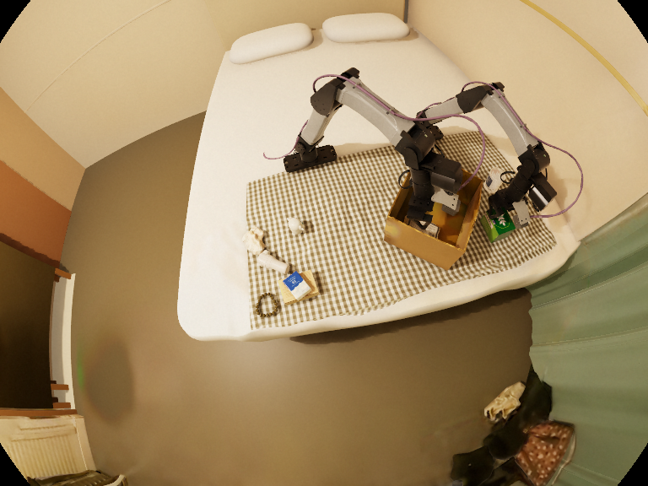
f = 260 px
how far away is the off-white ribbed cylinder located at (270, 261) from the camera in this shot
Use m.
0.797
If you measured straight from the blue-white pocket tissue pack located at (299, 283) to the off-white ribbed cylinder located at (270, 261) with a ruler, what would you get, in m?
0.125
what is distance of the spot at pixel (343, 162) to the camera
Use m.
0.968
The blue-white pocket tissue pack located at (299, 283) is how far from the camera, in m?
0.744
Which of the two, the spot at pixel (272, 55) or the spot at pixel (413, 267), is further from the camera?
spot at pixel (272, 55)
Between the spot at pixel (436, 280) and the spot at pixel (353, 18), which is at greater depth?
spot at pixel (353, 18)
